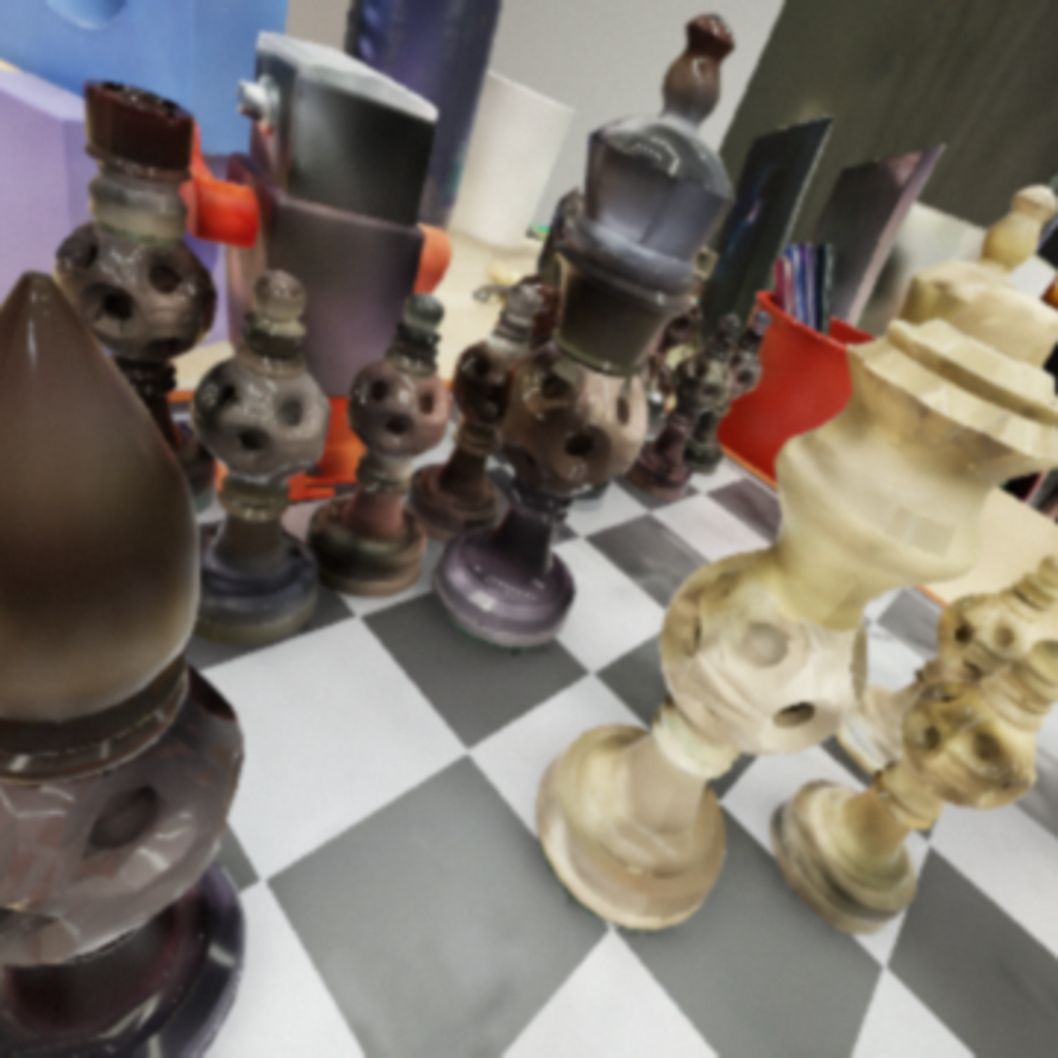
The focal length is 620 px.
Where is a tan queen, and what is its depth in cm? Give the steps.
Position in the image: (794, 689)
Endpoints: (558, 883), (1042, 302)
Size in pixels = sqrt((1042 - 558)^2 + (883 - 302)^2) = 756 px
Actual size ≈ 10.4 cm
Distance = focal length * actual size / size in pixels = 620 * 10.4 / 756 = 8.5 cm
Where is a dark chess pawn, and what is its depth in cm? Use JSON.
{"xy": [251, 433], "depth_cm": 10.3}
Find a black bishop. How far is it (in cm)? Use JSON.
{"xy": [54, 680], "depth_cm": 3.6}
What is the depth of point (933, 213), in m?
0.404
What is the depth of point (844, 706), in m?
0.081
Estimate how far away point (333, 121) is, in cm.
11.8
